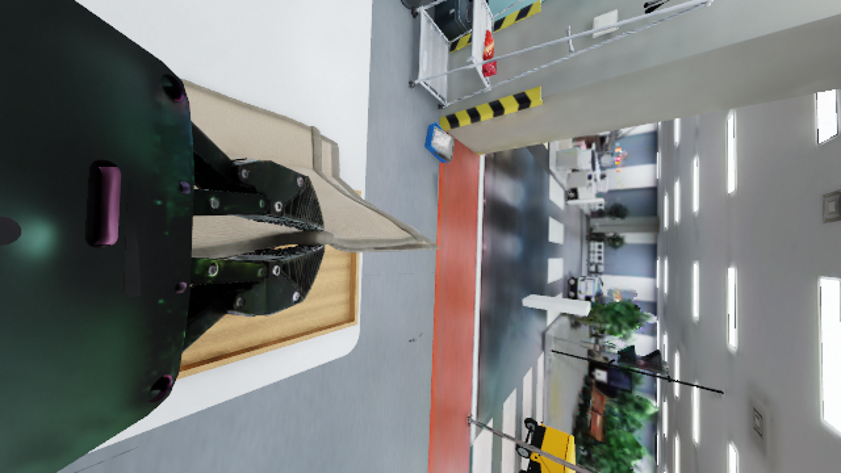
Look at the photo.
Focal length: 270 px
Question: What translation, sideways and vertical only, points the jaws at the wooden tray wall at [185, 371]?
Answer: 20.8 cm left / 15.6 cm down

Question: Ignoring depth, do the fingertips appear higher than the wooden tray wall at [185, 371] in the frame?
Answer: Yes

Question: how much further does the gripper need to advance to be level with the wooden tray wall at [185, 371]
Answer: Approx. 10.8 cm

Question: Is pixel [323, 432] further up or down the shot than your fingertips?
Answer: Down

